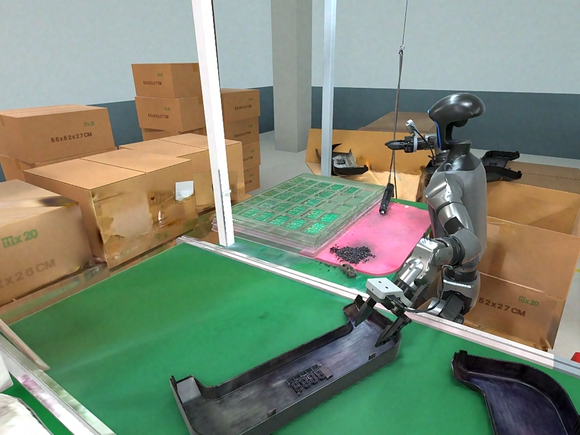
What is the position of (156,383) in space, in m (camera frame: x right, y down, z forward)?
(-0.276, 0.341, 0.765)

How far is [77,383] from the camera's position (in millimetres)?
766

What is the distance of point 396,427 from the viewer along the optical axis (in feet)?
2.182

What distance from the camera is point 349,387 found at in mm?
749

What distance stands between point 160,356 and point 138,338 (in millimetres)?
94

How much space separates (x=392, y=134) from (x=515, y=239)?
106.0 cm

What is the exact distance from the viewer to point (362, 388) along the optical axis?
745 mm

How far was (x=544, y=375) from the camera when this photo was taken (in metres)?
0.716

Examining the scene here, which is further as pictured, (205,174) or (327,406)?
(205,174)

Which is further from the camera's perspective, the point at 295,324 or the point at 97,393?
the point at 295,324

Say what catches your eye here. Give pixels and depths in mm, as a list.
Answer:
- tray [346,212]: 1419 mm
- pink mat [393,231]: 1391 mm
- black housing [346,161]: 2257 mm

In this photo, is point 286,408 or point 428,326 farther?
point 428,326

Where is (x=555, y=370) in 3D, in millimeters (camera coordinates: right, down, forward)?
(559, 321, 781)

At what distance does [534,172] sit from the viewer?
2139 millimetres

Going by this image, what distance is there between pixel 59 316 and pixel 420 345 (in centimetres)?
91.1

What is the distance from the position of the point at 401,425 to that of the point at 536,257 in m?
1.148

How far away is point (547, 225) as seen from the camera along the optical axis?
6.122 feet

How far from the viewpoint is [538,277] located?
1495 mm
